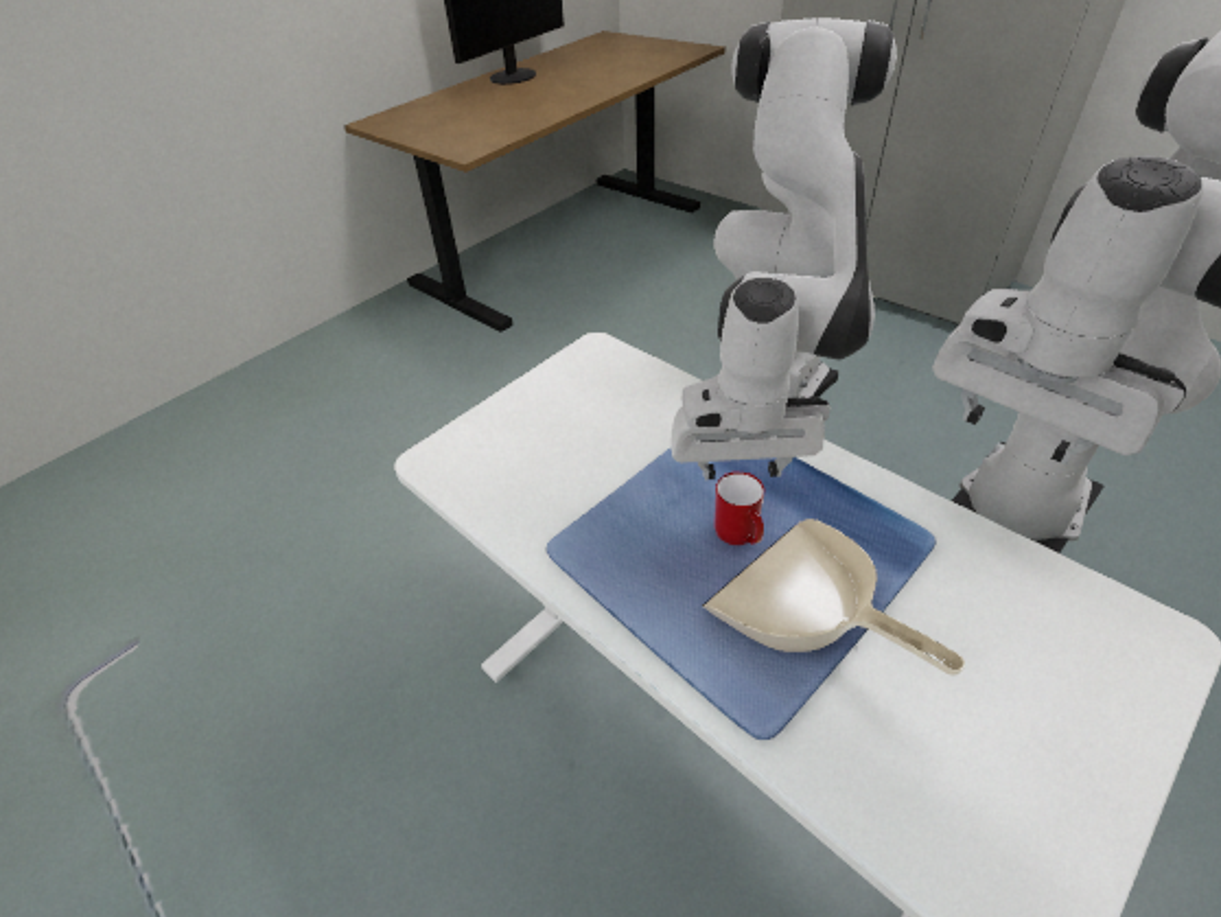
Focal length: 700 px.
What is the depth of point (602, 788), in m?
1.522
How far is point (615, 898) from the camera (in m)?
1.369
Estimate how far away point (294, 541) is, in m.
2.137
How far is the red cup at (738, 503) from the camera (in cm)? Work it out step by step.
Actual size ≈ 10.8 cm
Edge pixels: (738, 472), (738, 544)
Apparent size = 544 - 472 = 72 px
Distance = focal length · actual size / apparent size = 700 · 10.8 / 72 = 105.0 cm
